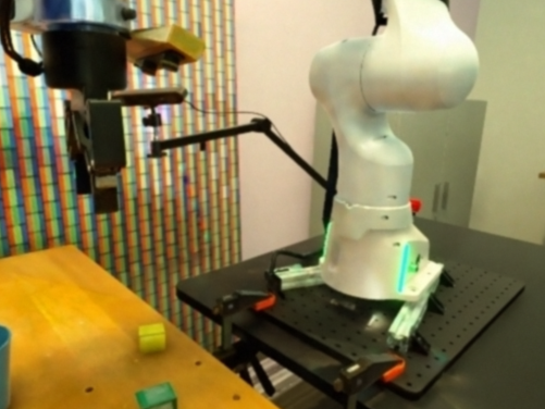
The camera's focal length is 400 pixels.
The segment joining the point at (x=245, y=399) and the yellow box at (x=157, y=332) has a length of 15 cm.
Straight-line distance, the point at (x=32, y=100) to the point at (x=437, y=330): 93 cm.
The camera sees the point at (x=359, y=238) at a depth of 62 cm.
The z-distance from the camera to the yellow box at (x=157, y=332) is 54 cm.
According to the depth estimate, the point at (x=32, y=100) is 88 cm from the camera.
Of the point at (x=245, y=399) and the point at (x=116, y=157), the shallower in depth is the point at (x=116, y=157).
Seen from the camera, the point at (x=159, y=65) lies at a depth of 44 cm.
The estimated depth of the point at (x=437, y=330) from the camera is 62 cm.
